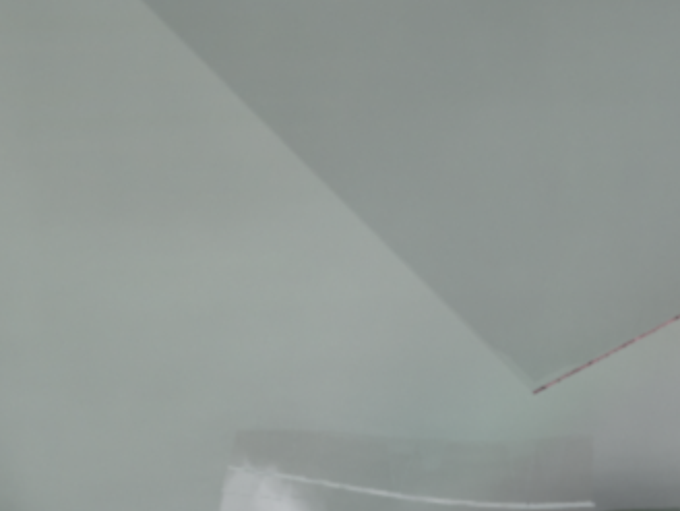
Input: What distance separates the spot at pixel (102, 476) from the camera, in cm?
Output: Around 16.6 cm.
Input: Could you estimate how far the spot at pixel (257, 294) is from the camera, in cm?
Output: Around 15.8 cm.
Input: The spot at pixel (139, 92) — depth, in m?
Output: Around 0.143 m.
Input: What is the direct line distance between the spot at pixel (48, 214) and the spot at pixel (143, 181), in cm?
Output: Around 1.3 cm.
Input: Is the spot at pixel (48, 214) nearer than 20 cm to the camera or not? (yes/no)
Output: Yes.
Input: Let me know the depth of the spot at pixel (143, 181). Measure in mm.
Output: Around 148 mm.
